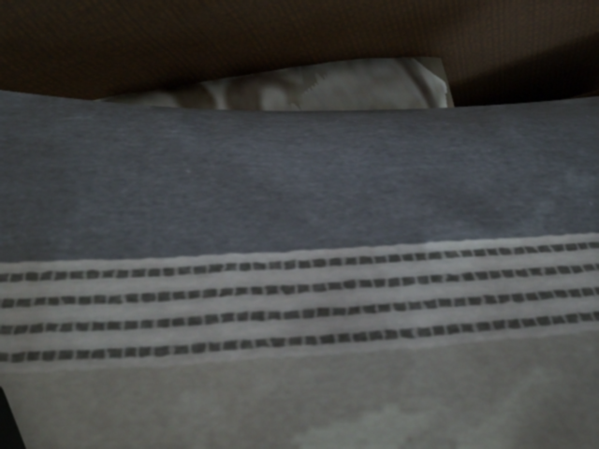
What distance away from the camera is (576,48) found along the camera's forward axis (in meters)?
0.433

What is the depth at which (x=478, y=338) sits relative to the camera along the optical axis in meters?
0.130

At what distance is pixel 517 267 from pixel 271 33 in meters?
0.240

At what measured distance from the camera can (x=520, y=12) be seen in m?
0.375

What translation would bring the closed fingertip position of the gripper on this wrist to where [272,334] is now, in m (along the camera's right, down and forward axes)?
(-0.010, 0.003, 0.037)

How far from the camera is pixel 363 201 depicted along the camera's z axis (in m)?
0.152

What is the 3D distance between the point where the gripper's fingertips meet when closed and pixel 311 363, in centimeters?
3.5

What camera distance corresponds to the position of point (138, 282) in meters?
0.135

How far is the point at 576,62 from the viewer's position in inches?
17.86

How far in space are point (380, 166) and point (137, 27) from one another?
192mm

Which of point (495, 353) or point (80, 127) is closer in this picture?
point (495, 353)

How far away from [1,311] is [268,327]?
0.207 ft

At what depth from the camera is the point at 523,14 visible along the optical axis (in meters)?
0.378

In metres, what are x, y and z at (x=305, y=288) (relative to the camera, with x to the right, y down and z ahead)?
(0.001, 0.015, 0.135)

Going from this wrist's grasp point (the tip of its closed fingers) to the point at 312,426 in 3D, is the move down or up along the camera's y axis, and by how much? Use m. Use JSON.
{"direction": "down", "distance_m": 0.020}

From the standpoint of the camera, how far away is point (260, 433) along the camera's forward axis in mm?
117

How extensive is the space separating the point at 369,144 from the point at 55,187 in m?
0.088

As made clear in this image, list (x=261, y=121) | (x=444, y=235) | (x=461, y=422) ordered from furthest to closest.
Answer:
(x=261, y=121) → (x=444, y=235) → (x=461, y=422)

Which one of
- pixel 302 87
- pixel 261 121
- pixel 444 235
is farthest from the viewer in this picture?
pixel 302 87

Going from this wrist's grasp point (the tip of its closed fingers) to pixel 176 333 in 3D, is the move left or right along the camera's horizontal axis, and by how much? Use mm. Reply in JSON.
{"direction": "left", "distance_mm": 31}

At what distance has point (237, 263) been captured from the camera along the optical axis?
0.452 ft

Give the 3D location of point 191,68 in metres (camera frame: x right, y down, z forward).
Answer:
(-0.066, -0.096, 0.346)

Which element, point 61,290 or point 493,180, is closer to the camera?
point 61,290

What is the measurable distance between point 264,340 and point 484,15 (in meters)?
0.319

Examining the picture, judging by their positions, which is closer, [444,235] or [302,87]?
[444,235]

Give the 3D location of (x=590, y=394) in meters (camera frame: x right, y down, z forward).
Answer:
(0.065, 0.038, 0.126)
